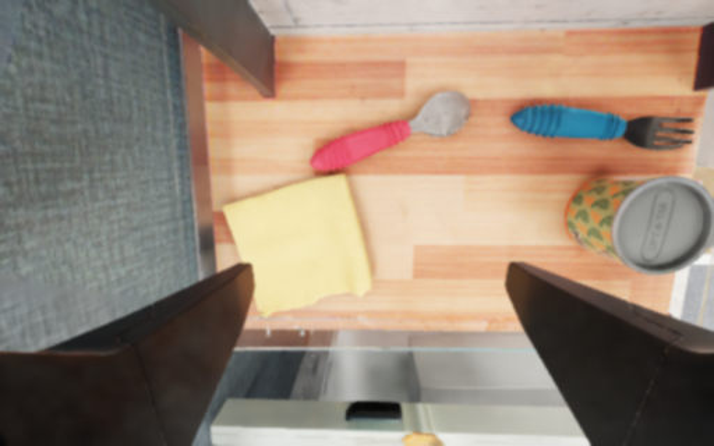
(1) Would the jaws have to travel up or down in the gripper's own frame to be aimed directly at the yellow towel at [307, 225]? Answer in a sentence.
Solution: Move the gripper down.
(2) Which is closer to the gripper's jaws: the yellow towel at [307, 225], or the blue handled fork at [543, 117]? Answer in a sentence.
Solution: Closer one's the yellow towel.
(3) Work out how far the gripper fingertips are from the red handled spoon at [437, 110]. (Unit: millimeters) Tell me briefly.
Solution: Close to 178 mm.
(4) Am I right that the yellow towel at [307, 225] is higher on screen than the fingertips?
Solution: Yes.
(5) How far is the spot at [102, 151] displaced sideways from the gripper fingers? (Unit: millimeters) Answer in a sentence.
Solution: It's 167 mm left.
